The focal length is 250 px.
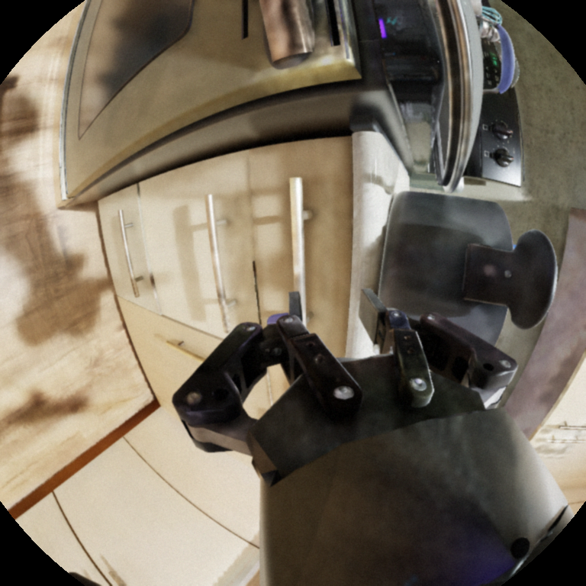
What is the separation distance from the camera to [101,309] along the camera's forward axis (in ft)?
2.286

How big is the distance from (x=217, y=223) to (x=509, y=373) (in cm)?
32.3

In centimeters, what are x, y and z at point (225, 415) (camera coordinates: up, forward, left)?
(-3.9, 7.0, 2.1)

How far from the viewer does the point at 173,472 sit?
22.74 inches

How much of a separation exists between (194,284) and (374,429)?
1.315ft

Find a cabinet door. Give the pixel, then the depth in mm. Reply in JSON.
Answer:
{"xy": [185, 540], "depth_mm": 373}

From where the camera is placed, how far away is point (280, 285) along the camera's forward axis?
1.024 ft

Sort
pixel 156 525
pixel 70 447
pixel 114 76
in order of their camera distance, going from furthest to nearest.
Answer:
1. pixel 70 447
2. pixel 156 525
3. pixel 114 76

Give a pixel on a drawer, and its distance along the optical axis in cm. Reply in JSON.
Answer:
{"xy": [217, 268], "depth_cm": 31.9}

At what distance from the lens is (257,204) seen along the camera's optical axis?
284 millimetres

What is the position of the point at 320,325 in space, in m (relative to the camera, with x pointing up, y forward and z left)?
(-0.040, 0.305, -0.034)

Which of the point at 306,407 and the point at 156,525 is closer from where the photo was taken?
the point at 306,407

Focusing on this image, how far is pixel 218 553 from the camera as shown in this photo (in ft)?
1.161

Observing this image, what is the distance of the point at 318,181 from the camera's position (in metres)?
0.239

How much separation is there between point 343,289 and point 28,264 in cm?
86.6

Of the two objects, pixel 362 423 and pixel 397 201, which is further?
pixel 397 201

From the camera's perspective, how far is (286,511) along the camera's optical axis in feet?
0.112

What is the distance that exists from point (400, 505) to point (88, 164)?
476 mm

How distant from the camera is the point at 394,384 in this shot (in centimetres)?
7.8
